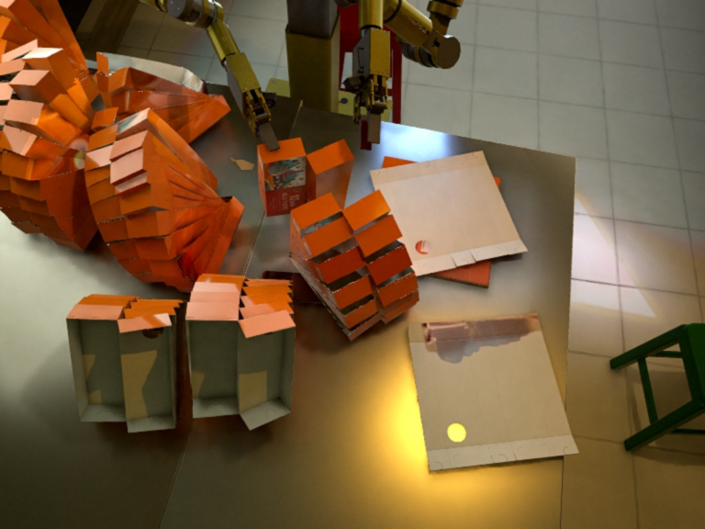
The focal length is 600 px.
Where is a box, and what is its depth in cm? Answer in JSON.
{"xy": [282, 196], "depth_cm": 134.9}
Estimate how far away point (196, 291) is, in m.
1.145
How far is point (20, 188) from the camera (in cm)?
133.8
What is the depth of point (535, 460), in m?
1.296
